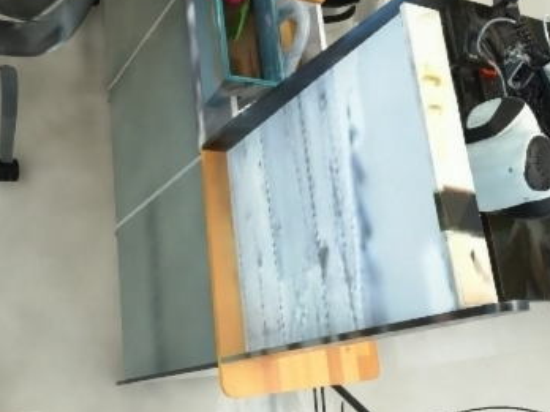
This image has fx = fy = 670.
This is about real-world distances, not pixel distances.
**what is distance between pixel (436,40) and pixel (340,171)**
around 19 cm

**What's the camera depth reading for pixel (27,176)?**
around 151 cm

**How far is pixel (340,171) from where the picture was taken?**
around 83 cm

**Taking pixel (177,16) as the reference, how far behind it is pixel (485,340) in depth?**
around 84 cm

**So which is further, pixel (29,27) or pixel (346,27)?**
pixel (346,27)

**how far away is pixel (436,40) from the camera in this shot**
around 72 cm

